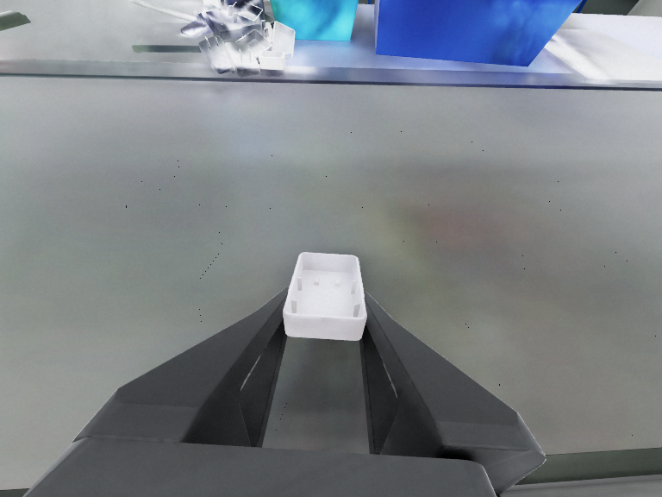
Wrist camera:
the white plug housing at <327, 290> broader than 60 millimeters No.
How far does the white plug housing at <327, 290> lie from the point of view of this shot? 12.5 centimeters.
